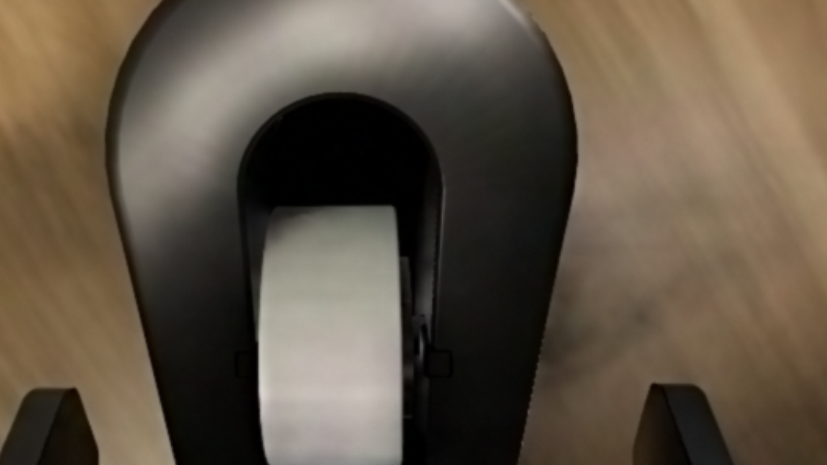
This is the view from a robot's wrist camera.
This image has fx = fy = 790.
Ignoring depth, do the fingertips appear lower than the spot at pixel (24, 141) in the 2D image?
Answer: Yes.
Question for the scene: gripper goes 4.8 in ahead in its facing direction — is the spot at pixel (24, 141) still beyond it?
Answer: No.
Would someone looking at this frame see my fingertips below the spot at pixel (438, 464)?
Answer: No.
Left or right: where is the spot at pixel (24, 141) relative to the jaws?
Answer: Left.
